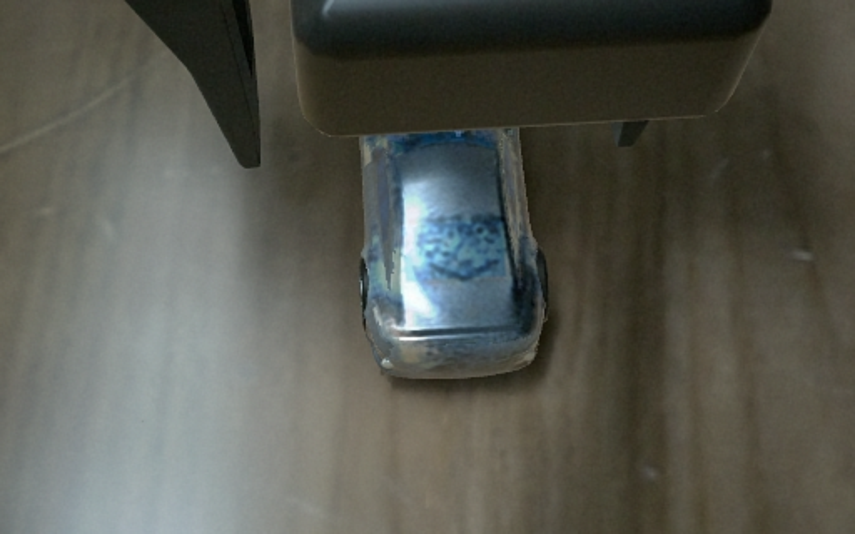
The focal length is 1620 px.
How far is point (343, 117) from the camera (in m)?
0.15
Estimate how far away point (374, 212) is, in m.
0.29
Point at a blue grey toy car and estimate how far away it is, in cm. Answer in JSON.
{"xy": [443, 294], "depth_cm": 27.8}
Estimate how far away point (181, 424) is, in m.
0.29
